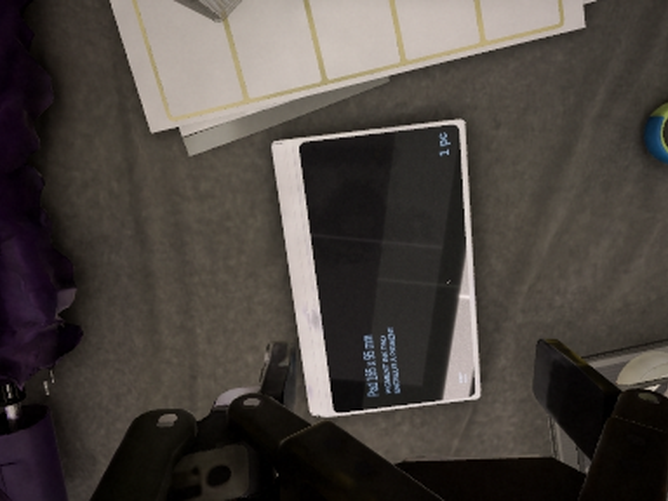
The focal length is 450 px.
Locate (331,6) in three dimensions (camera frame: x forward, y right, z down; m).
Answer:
(0.271, -0.001, -0.149)

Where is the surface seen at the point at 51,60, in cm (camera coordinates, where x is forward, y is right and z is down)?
(28.2, -17.6, -11.9)

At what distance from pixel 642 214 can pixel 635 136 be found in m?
0.054

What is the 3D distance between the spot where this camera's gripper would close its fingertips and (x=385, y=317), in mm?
129

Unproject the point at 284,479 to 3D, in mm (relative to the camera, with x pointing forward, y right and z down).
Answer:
(90, -10, 46)

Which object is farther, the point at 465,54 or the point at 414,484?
the point at 465,54

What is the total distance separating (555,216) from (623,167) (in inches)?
2.21

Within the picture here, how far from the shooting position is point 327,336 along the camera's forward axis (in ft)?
0.986

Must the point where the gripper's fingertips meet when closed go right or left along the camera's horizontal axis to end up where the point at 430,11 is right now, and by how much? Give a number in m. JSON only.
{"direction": "right", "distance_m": 0.030}

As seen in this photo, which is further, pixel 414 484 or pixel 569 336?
pixel 569 336

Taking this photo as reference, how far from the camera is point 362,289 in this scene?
294 mm

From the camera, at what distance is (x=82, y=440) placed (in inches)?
13.02

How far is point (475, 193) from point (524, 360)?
0.129 m

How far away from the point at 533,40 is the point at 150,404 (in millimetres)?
357

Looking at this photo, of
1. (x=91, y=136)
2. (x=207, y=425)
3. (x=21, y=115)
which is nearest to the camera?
(x=207, y=425)

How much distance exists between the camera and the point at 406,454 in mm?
338

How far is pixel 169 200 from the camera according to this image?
300 mm

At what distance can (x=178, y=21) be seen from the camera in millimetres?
273

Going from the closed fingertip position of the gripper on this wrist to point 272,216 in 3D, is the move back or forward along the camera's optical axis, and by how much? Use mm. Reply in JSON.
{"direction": "forward", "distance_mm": 132}

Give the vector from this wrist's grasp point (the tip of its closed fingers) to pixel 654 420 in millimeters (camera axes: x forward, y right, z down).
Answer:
(-68, 45, 0)

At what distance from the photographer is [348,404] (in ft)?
1.020

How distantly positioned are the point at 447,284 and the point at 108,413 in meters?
0.261

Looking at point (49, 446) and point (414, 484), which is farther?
point (49, 446)

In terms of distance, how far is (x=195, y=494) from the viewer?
0.102m

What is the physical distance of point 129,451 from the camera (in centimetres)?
9.1

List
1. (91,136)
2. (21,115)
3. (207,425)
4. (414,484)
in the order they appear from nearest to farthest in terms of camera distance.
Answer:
(414,484), (207,425), (21,115), (91,136)

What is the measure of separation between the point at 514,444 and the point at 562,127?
0.235 meters
